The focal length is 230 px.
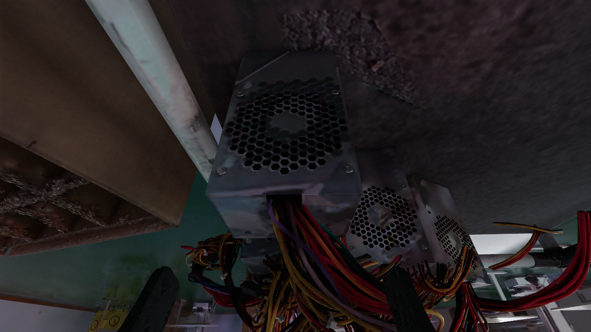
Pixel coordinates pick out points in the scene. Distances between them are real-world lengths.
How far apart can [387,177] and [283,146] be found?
189mm

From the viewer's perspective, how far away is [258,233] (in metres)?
0.164

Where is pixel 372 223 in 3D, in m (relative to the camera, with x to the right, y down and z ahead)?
(0.084, 0.063, 0.254)

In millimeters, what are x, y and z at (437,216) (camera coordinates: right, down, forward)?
(206, 73, 336)

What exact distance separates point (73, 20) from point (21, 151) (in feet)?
0.482

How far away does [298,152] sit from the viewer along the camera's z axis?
0.138 metres

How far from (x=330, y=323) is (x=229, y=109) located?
0.157m

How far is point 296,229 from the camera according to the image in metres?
0.119

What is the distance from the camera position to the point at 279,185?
12.4 cm

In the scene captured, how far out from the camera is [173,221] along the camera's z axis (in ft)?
0.898

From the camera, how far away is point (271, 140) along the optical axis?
0.487ft

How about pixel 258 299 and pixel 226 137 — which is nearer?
pixel 226 137

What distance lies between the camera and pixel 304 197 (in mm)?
123

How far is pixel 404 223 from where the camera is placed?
25.0 centimetres

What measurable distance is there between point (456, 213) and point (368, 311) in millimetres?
333

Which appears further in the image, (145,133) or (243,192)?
(145,133)

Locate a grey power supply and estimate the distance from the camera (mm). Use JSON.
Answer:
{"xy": [278, 143], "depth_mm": 147}

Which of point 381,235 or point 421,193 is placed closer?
point 381,235
